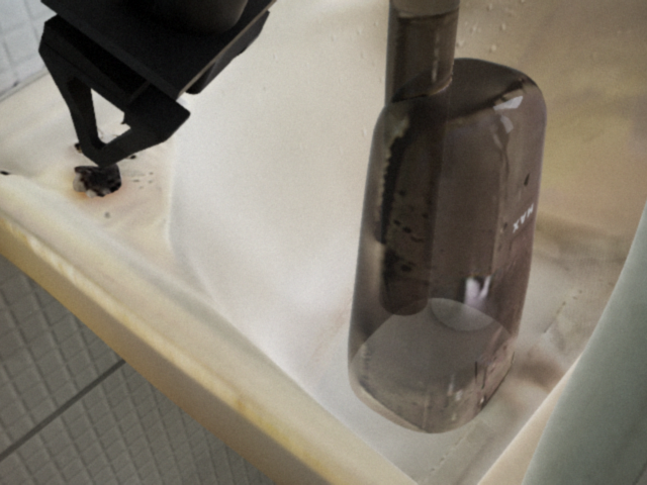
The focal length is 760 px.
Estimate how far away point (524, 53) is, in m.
0.628
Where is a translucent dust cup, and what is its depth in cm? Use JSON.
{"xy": [451, 120], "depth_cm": 36.6}
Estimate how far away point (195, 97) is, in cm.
50.6
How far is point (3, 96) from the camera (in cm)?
44.4
